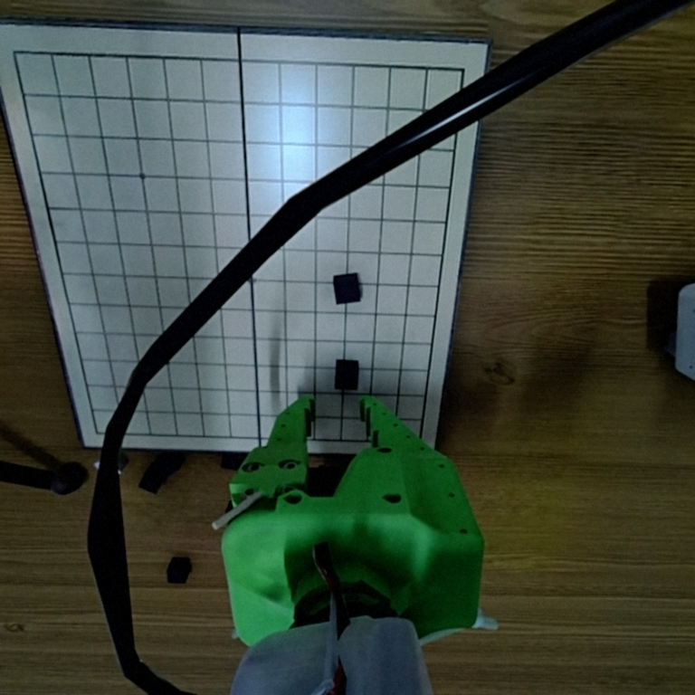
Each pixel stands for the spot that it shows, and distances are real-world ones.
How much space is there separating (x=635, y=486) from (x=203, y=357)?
25.7 cm

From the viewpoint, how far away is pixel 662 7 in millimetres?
38

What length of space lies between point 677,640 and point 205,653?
1.110 feet

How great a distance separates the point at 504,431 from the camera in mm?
241

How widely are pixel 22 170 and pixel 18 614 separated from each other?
299 millimetres

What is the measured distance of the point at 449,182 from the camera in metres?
0.18

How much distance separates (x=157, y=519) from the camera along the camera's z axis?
10.44 inches

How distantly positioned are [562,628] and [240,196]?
348 millimetres

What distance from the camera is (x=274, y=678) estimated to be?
0.222 feet

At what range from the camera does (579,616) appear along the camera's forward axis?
29.8cm

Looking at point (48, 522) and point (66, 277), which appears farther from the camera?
point (48, 522)

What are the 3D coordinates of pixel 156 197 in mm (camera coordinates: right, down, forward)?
(-80, -62, 180)

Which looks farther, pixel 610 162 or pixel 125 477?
pixel 125 477

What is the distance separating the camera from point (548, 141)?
18.6 cm

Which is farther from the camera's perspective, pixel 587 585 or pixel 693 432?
pixel 587 585

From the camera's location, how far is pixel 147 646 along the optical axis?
30.9 centimetres

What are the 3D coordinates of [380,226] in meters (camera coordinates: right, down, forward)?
(0.014, -0.052, 0.184)

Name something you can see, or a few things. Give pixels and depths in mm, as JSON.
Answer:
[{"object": "black cube", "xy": [348, 366], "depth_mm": 199}]
